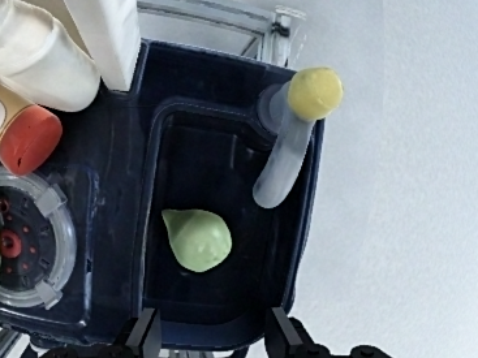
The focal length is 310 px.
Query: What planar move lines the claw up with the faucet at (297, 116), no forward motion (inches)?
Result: Right by 1.5 in / up by 3.9 in.
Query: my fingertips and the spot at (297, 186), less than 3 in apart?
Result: No.
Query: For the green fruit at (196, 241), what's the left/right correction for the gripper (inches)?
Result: Left by 0.3 in.
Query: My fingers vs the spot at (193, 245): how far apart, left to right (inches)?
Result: Left by 0.4 in.
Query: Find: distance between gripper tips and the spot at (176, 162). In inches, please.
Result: 4.0 in.
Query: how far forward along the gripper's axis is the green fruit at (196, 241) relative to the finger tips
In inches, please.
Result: 1.1 in.
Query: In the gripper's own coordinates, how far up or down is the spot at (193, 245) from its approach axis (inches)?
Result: Up by 1.4 in.
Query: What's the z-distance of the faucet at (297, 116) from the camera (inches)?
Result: 5.2 in.
